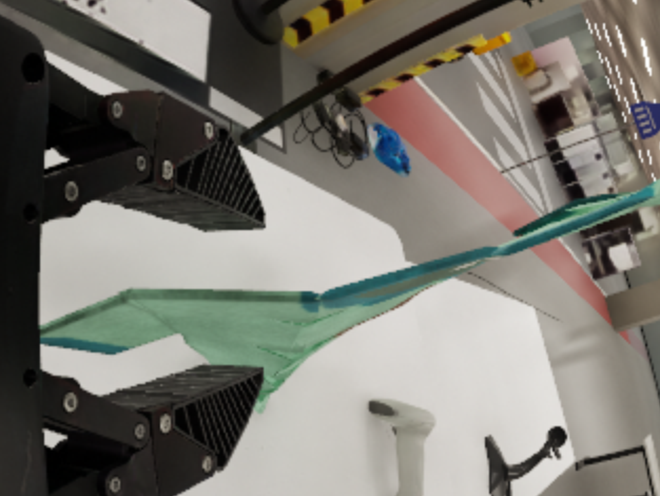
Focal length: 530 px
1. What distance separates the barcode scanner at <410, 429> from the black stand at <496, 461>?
Roughly 0.529 m.
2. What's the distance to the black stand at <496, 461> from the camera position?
Roughly 1.077 m.
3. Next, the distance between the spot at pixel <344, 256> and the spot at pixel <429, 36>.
Roughly 1.048 m.
